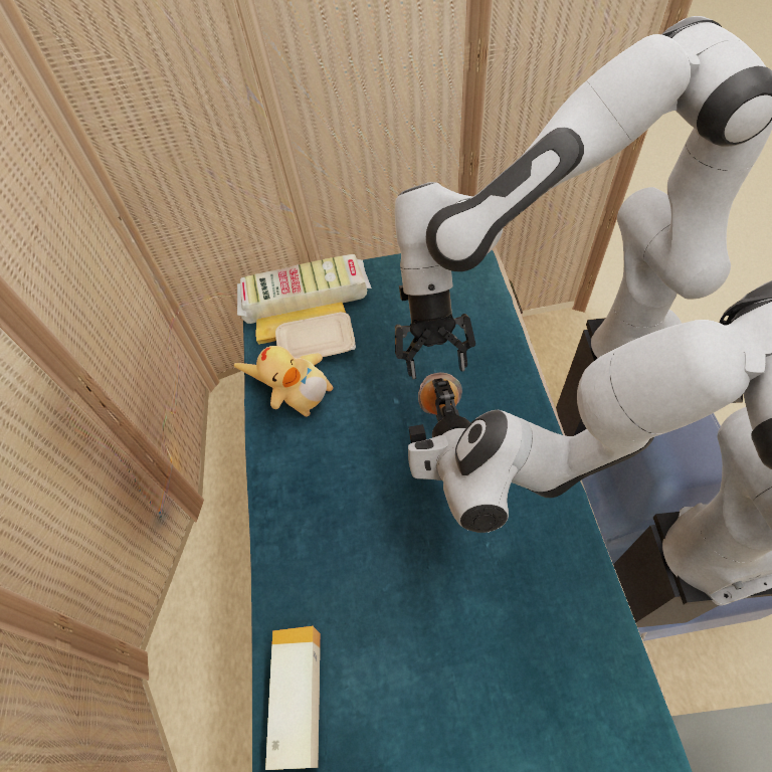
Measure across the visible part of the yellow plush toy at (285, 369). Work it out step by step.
Physical size: about 17.1 cm
Endpoints: (265, 347), (317, 404)
Size in pixels = sqrt((317 - 265)^2 + (404 - 347)^2) = 77 px
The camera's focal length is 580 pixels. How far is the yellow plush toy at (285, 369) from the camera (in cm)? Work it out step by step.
Depth = focal length * physical size / size in pixels = 580 * 17.1 / 77 = 128.8 cm
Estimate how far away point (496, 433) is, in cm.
83.1
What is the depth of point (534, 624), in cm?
107.6
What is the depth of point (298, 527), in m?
1.208
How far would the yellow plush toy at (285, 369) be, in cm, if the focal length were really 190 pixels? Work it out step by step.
Depth = focal length * physical size / size in pixels = 190 * 17.1 / 77 = 42.2 cm
